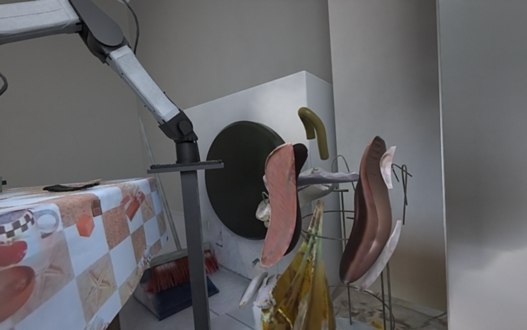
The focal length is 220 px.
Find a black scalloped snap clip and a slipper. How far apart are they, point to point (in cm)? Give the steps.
Black scalloped snap clip: at (55, 187), depth ~ 35.1 cm
Slipper: at (286, 204), depth ~ 36.1 cm
Offset in the image plane ~ 36.9 cm
Depth offset = 36.1 - 35.1 = 1.0 cm
Straight-line distance = sqrt(offset in the image plane**2 + depth offset**2) = sqrt(36.9**2 + 1.0**2) = 36.9 cm
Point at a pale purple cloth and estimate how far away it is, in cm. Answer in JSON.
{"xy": [329, 178], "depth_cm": 44.7}
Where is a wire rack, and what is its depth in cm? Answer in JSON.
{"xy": [390, 308], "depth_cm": 50.5}
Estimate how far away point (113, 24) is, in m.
0.511
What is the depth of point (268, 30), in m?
1.599
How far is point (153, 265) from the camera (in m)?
1.004
